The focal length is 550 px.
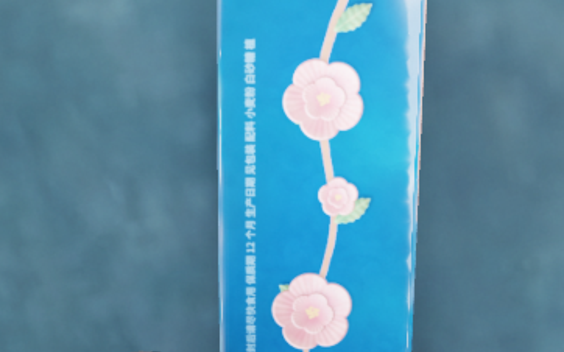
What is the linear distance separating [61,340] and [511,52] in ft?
0.61

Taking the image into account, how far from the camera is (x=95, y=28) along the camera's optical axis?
0.19 meters

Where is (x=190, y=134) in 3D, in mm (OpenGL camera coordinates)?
(-31, 14, -192)

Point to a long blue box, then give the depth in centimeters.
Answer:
(323, 257), 13.8 centimeters

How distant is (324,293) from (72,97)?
0.375ft

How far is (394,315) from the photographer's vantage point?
0.14 metres

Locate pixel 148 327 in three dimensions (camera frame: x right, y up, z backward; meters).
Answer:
(-0.048, -0.055, -0.198)

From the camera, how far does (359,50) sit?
0.439 feet

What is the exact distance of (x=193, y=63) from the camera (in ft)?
0.62

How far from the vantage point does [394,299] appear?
13.7 cm

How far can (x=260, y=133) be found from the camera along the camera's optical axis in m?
0.14

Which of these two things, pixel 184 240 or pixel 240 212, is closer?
pixel 240 212

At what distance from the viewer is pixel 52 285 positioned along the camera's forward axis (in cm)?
19.9

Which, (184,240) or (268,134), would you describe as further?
(184,240)

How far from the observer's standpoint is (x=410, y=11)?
13.2 centimetres

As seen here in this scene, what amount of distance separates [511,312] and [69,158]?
0.539 ft

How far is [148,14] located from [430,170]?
108 millimetres
